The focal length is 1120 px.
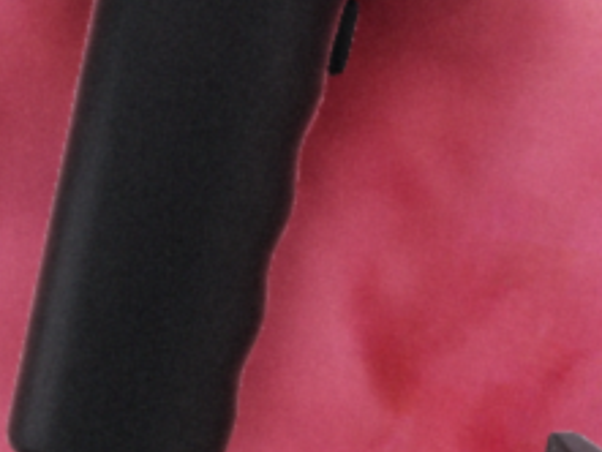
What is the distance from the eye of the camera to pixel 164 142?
0.179m

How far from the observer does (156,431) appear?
0.599 feet

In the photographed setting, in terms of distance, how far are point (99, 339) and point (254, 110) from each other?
4.5 cm

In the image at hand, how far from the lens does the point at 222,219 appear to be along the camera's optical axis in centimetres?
18.2

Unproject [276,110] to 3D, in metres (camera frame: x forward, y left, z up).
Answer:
(0.184, 0.004, 0.019)

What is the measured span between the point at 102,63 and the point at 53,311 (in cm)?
4.2

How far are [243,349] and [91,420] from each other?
0.028 metres

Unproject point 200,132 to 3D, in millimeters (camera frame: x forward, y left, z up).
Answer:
(180, 16, 15)

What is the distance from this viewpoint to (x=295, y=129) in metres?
0.188

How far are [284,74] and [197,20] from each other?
17 mm

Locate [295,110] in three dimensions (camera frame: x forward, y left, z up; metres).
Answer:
(0.186, 0.001, 0.019)

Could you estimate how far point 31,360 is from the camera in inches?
7.28

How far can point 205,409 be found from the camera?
18.6 centimetres

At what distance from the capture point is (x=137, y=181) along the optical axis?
180mm

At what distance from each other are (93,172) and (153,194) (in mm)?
11

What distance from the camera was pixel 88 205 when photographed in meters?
0.181

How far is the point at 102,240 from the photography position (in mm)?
180

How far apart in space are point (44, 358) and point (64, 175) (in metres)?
0.030
